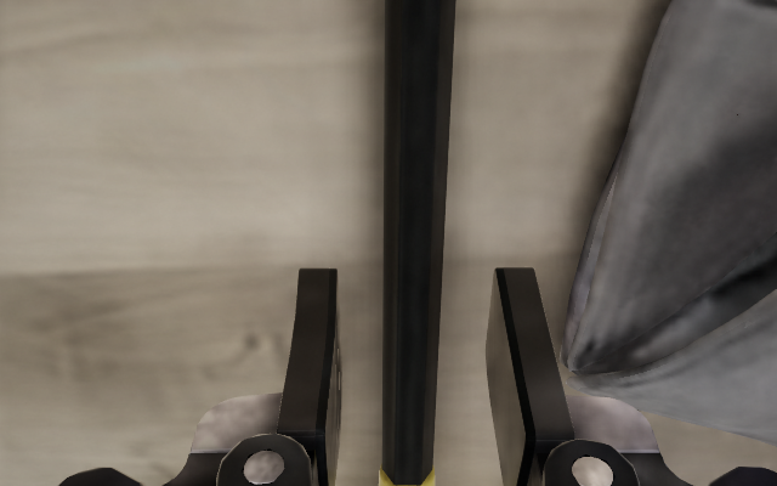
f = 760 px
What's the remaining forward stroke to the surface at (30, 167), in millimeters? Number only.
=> 25
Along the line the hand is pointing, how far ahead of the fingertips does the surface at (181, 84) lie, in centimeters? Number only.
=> 2.6
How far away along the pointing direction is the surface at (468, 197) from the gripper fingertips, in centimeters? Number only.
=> 2.2
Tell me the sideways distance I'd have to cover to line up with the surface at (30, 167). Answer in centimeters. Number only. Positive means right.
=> -7.5
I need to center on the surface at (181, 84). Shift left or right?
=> left
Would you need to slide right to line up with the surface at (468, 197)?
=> yep
